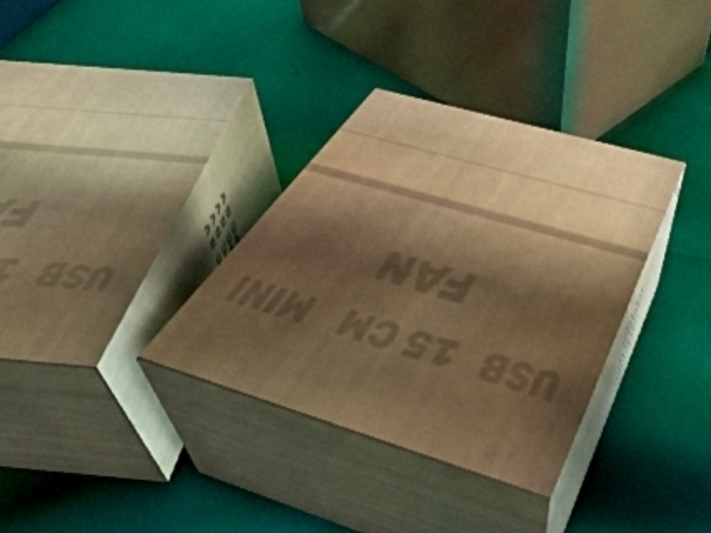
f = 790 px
Comparing how far the closed brown box near column 64, row 175 and the point at column 605, row 293 are from the camera, the nearer is the point at column 605, row 293.
In this photo, of the point at column 315, row 99 and the point at column 522, row 458, the more distant one is the point at column 315, row 99.
The distance separating the closed brown box near column 64, row 175 and the point at column 522, row 458 is roughly 30 centimeters.
From the camera's viewpoint, the farther of the point at column 164, row 125 and the point at column 686, row 145 is the point at column 686, row 145.
The point at column 638, row 350 sits 45 centimeters from the camera.
